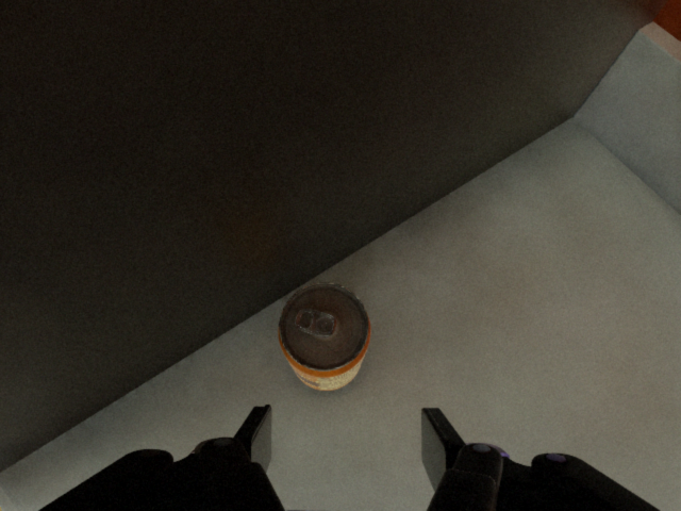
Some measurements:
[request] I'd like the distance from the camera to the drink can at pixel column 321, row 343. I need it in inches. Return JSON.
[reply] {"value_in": 10}
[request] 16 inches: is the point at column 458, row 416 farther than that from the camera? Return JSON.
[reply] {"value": false}
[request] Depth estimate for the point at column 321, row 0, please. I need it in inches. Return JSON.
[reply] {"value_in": 6}
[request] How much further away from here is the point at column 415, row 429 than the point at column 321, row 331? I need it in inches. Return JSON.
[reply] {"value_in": 3}
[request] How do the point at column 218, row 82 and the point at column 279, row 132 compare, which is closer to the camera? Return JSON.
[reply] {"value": "point at column 218, row 82"}
